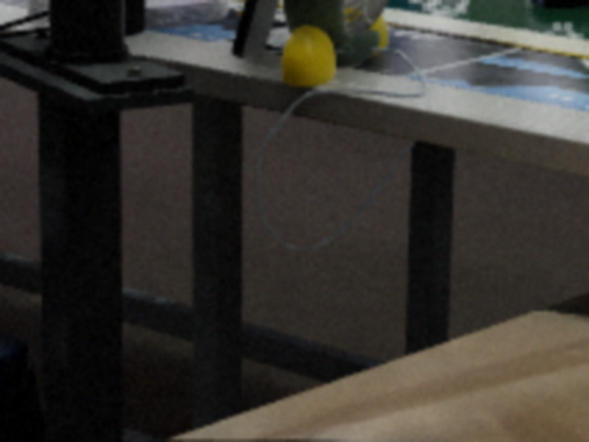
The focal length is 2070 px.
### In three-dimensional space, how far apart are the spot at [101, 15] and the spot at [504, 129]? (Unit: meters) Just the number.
0.35

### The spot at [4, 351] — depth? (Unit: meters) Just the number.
1.97

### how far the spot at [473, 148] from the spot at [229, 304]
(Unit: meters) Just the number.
0.68

